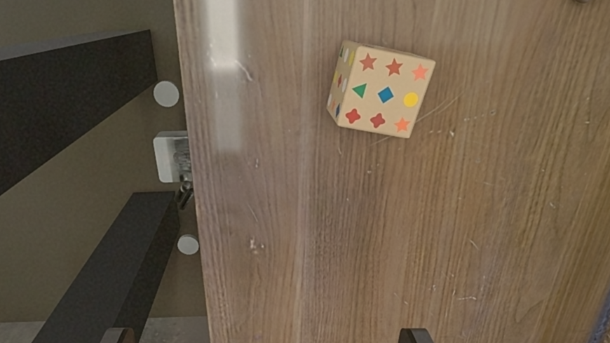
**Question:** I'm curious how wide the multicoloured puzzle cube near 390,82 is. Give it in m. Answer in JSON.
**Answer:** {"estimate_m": 0.073}

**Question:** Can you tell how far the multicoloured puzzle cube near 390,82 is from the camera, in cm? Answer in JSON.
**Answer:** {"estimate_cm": 28.0}

